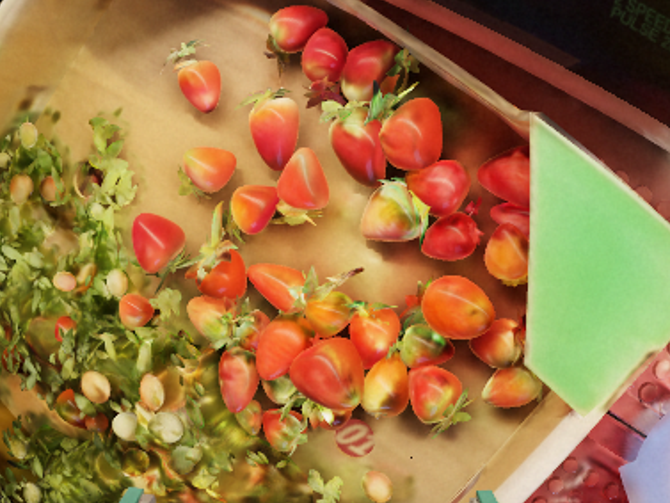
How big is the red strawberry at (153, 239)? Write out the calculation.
True size ≈ 2.7 cm
Endpoints: (134, 220), (173, 259)
Size in pixels = √((173 − 134)² + (259 − 220)²) = 55 px
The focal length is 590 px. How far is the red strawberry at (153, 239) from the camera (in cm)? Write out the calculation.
Depth = focal length × true size / size in pixels = 590 × 2.7 / 55 = 29.0 cm
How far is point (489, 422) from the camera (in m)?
0.258
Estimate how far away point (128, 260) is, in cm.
30.9
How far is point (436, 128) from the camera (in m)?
0.240
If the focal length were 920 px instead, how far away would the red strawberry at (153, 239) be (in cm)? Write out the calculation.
Depth = focal length × true size / size in pixels = 920 × 2.7 / 55 = 45.2 cm
